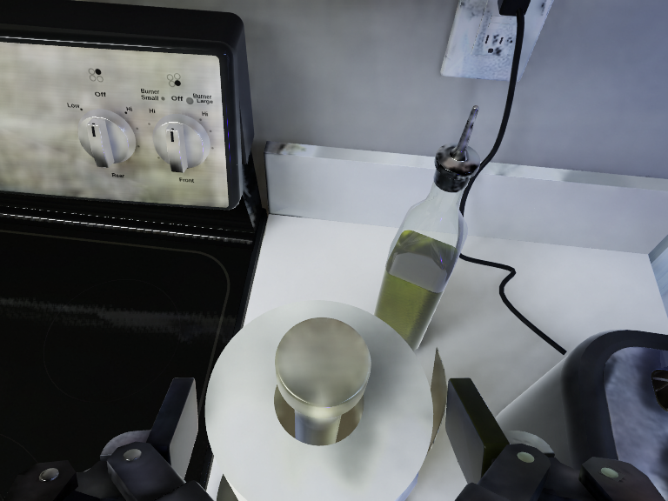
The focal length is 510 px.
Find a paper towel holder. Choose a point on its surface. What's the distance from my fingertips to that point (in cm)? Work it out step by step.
Where the fingertips would meet: pixel (321, 384), depth ~ 18.7 cm
Paper towel holder: pixel (315, 388), depth ~ 18.1 cm
Forward = object depth - fingertip depth = 18.1 - 18.7 = -0.6 cm
Right of the fingertips ~ -0.2 cm
Down from the fingertips ~ 0.0 cm
Total distance = sqrt(forward**2 + right**2 + down**2) = sqrt((-0.6)**2 + (-0.2)**2 + 0.0**2) = 0.6 cm
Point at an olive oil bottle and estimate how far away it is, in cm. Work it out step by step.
Position in the image: (421, 270)
Edges: (389, 248), (450, 275)
Apparent size = sqrt((450 - 389)**2 + (275 - 248)**2) = 67 px
True size ~ 5.6 cm
Distance from the camera = focal length * true size / apparent size = 510 * 5.6 / 67 = 42.6 cm
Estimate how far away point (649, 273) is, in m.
0.616
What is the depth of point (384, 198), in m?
0.613
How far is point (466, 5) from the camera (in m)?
0.442
